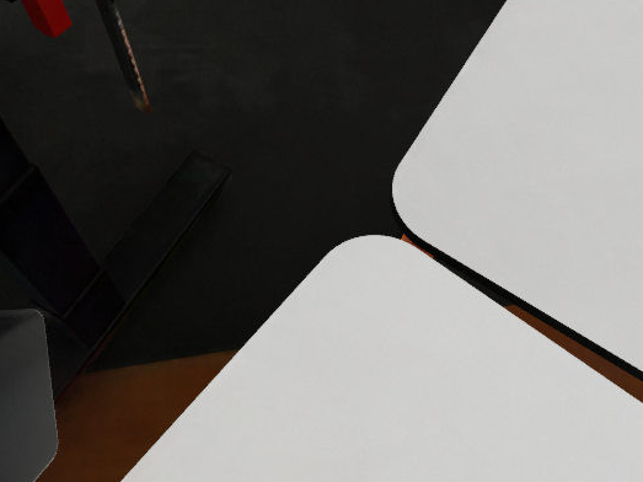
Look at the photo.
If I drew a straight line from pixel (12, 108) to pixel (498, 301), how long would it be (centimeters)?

90.1 centimeters

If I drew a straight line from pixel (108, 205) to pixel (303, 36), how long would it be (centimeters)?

50.5 centimeters

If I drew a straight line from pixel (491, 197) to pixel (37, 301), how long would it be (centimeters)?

60.1 centimeters

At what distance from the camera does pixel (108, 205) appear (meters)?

1.095 meters

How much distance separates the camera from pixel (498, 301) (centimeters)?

106.2 centimeters

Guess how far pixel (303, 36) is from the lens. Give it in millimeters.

1287 millimeters

